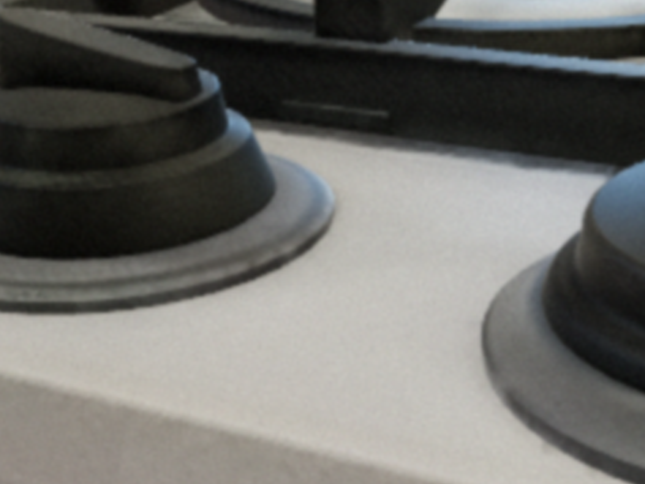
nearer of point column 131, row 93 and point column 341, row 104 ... point column 131, row 93
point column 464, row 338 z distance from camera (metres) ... 0.143
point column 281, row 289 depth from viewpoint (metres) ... 0.156
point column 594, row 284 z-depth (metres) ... 0.130
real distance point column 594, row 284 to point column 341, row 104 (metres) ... 0.075
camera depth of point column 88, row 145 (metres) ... 0.160
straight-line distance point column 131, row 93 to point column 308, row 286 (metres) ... 0.030
